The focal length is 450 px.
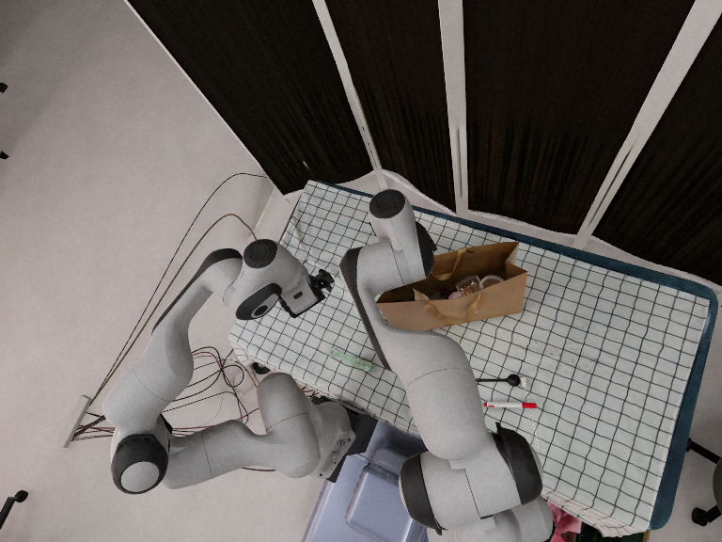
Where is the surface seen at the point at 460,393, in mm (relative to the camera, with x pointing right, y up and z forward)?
(143, -177, 649)

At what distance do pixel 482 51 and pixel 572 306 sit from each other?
782mm

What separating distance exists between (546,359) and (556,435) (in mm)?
211

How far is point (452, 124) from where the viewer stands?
1396mm

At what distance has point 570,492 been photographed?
121.1 cm

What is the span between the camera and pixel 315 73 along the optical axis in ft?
5.199

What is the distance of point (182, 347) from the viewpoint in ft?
3.085

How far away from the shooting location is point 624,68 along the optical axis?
103.7 cm

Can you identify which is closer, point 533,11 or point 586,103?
point 533,11

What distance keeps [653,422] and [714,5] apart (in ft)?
3.276

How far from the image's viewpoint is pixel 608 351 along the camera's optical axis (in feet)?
4.297

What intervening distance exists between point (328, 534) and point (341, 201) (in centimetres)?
122.0

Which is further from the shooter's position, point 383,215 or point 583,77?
point 583,77

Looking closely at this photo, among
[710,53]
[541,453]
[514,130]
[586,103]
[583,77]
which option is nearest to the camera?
[710,53]

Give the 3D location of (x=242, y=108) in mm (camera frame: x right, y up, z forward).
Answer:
(-458, 625, 1731)

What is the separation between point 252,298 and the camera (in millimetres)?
923

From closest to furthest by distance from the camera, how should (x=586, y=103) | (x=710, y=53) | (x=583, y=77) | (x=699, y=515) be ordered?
(x=710, y=53) → (x=583, y=77) → (x=586, y=103) → (x=699, y=515)

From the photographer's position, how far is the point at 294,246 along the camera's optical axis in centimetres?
166.4

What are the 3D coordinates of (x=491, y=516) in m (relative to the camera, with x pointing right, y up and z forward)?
(0.197, -0.370, 0.679)

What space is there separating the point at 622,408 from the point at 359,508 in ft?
2.619

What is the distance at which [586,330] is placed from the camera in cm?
134.2

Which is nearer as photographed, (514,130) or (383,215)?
(383,215)

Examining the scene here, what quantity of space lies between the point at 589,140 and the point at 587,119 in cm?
10.0
